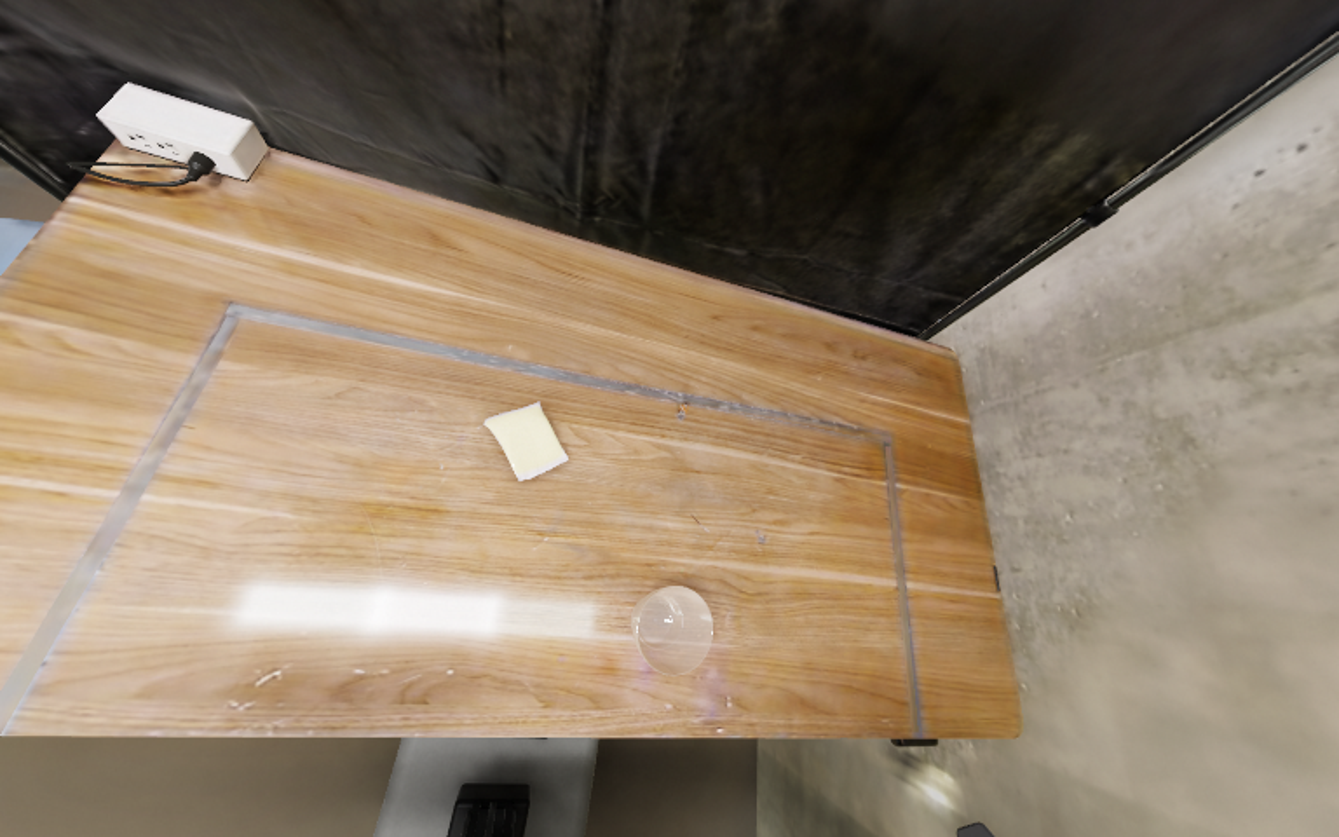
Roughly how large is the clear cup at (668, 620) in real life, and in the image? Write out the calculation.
Actual size ≈ 9.6 cm
Edges: (654, 591), (693, 669)
Apparent size = √((693 − 654)² + (669 − 591)²) = 87 px
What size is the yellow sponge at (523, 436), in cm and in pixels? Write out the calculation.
Actual size ≈ 9.8 cm
Edges: (510, 411), (542, 472)
Apparent size = √((542 − 510)² + (472 − 411)²) = 69 px
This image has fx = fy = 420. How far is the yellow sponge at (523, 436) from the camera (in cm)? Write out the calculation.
Depth = focal length × actual size ÷ apparent size = 420 × 9.8 ÷ 69 = 59.7 cm
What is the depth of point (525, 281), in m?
0.68
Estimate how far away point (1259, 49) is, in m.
0.46
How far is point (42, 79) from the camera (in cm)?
55.2
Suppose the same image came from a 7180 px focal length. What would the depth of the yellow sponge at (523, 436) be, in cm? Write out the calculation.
Depth = focal length × actual size ÷ apparent size = 7180 × 9.8 ÷ 69 = 1019.8 cm
